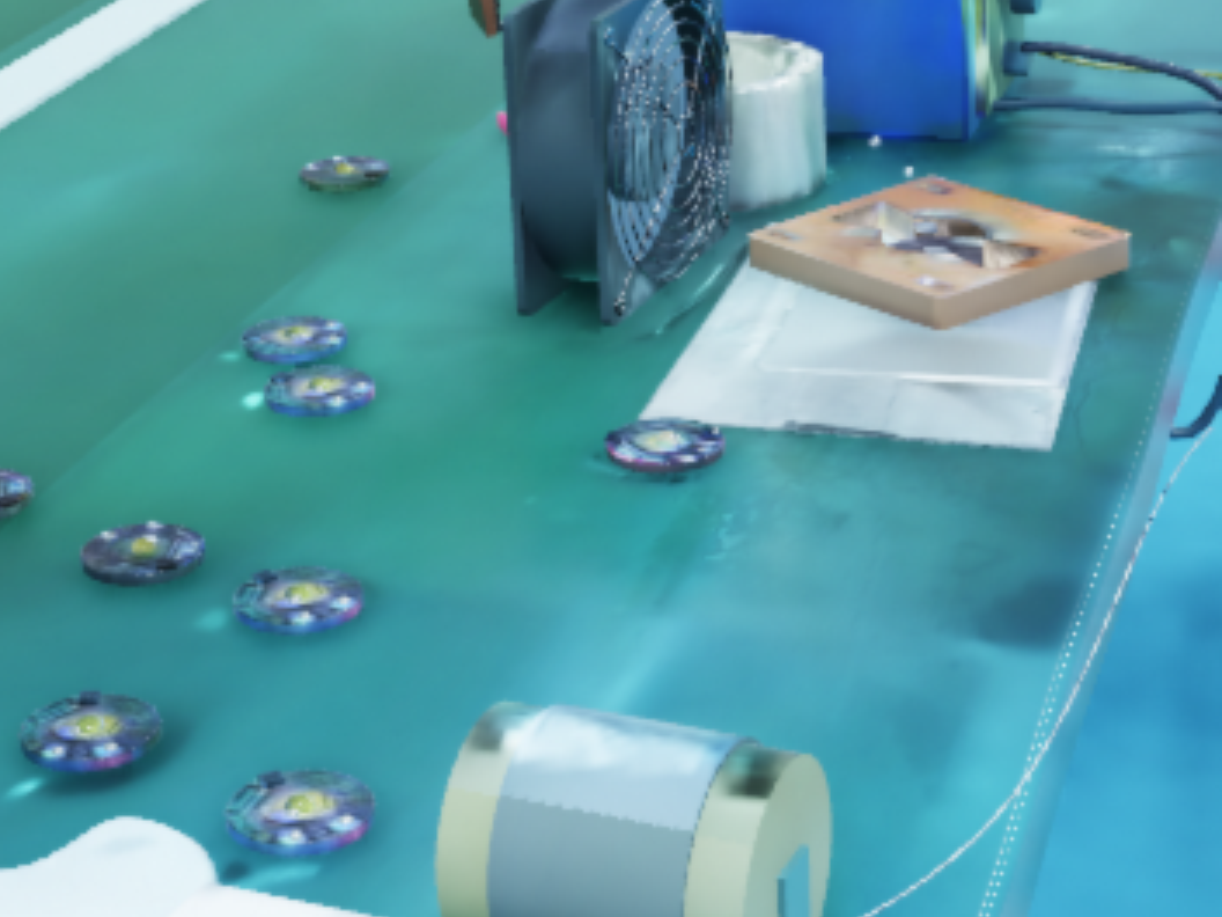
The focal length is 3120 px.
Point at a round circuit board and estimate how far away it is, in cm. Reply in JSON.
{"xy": [328, 800], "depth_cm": 84.1}
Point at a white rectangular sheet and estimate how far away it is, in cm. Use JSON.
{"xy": [758, 342], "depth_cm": 115.0}
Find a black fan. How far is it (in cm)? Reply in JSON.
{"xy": [626, 39], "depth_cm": 116.5}
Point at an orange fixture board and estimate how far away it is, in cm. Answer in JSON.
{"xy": [994, 251], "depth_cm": 119.8}
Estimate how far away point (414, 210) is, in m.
1.332
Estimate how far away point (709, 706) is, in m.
0.887
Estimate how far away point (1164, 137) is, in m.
1.358
